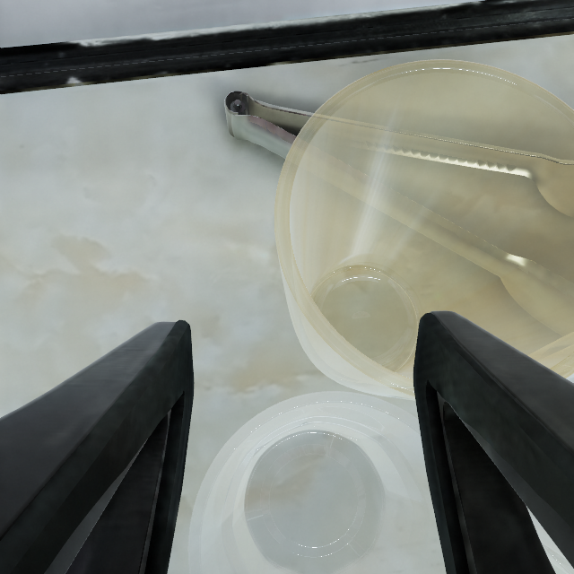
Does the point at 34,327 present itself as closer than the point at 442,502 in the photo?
No

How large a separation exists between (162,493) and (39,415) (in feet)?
0.102

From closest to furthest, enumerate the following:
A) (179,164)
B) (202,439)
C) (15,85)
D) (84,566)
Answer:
(84,566) → (202,439) → (179,164) → (15,85)

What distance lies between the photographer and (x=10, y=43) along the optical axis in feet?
0.999

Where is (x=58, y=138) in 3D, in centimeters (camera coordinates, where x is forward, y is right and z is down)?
(27.9, -11.7, -7.6)

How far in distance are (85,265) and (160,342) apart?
0.682 ft

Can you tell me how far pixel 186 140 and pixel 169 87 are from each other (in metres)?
0.033

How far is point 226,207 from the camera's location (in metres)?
0.273

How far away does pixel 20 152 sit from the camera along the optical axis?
0.277 meters

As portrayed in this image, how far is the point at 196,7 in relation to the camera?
302 millimetres

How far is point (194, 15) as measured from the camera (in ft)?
1.005

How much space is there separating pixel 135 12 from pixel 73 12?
1.29 inches

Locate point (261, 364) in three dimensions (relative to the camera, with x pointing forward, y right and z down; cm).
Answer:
(25.4, -1.2, 3.6)

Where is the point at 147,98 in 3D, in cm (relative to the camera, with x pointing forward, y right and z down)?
(28.7, -7.3, -9.9)

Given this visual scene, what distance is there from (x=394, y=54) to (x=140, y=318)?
19.5 centimetres

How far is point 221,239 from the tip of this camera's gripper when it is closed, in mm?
190

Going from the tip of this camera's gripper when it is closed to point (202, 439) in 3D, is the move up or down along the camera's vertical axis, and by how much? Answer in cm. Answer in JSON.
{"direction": "down", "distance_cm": 5.7}

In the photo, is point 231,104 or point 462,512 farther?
point 231,104

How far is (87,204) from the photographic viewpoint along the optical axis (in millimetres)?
271

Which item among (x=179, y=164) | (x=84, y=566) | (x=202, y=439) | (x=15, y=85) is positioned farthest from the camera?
(x=15, y=85)

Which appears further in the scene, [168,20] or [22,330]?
[168,20]

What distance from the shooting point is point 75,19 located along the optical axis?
0.976ft

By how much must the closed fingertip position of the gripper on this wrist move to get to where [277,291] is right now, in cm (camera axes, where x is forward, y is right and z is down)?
(17.8, -0.7, -0.9)

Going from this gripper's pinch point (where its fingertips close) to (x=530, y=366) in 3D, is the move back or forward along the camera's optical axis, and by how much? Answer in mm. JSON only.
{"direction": "back", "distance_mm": 26}

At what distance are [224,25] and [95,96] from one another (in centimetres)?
8.7

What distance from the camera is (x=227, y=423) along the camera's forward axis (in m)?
0.247

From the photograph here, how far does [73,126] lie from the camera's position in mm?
281
